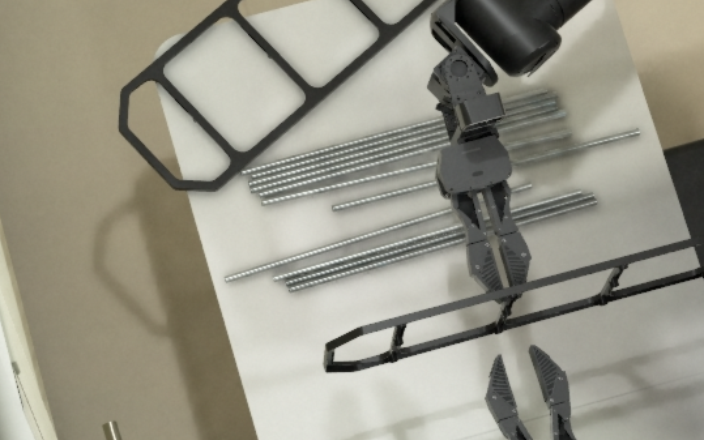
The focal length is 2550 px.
Estimate the camera's range to the surface at (698, 43). Tell me briefly.
The camera is 401 centimetres from the surface at (698, 43).
How far away from the viewer does the silver metal rod at pixel (303, 167) sit? Tell me briefly.
Roughly 327 centimetres.
Distance of the surface at (261, 55) from the lens? Tell me briefly.
That's 332 centimetres.
From the camera's point of view, is the surface at (628, 242) more than 200 centimetres away?
Yes.
How far does the surface at (105, 180) lie from the point of view of this shot? Tell me briefly.
391 centimetres, roughly.
The surface at (239, 55) — depth? Tell me briefly.
332 centimetres or so.
